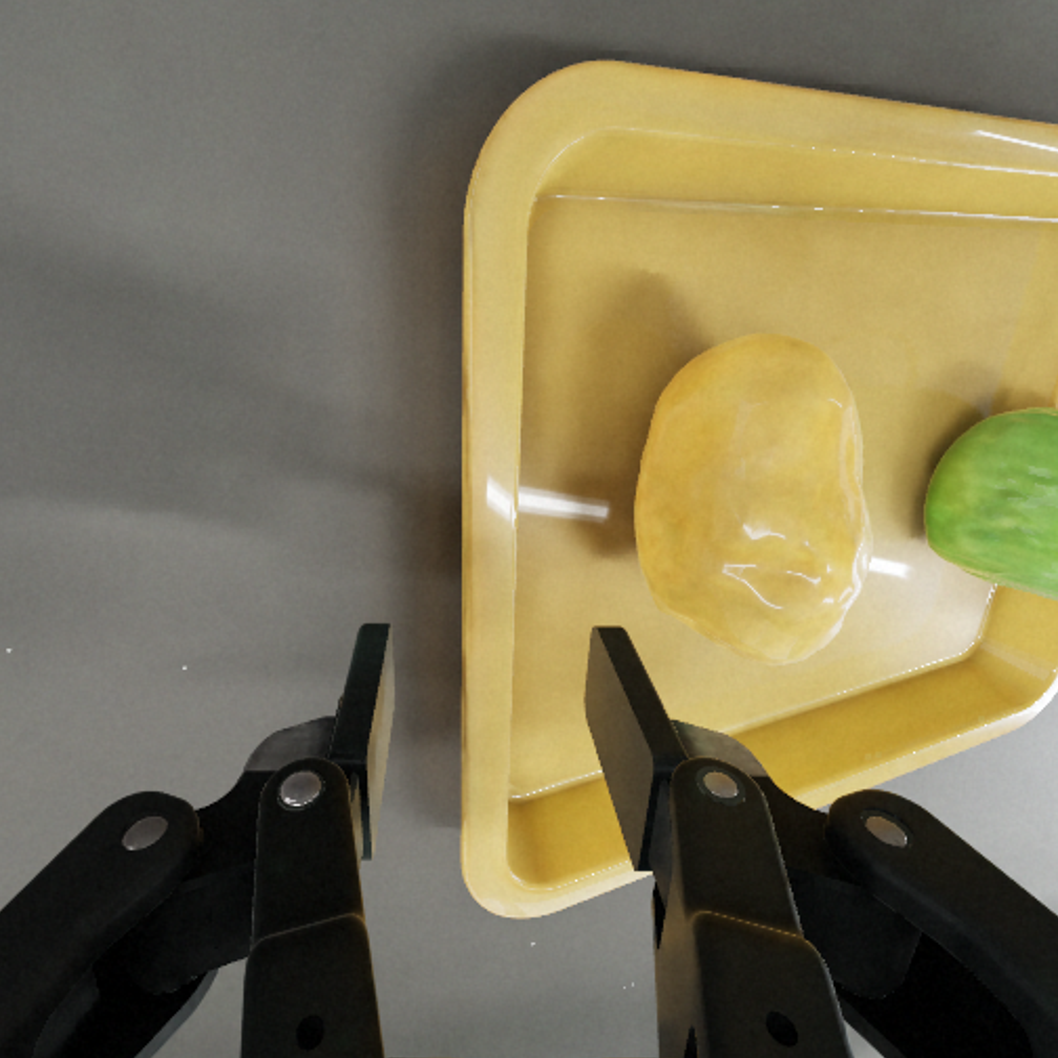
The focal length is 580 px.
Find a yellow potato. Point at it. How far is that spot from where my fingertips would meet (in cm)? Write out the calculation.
Where the fingertips would meet: at (484, 654), depth ~ 12.5 cm
Yellow potato: at (779, 485), depth ~ 14.1 cm
Forward = object depth - fingertip depth = 14.1 - 12.5 = 1.6 cm
Right of the fingertips ~ 7.3 cm
Down from the fingertips ~ -3.6 cm
Distance = sqrt(forward**2 + right**2 + down**2) = sqrt(1.6**2 + 7.3**2 + (-3.6)**2) = 8.3 cm
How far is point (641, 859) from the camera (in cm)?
9.0
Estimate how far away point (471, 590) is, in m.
0.157
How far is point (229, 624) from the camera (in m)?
0.170
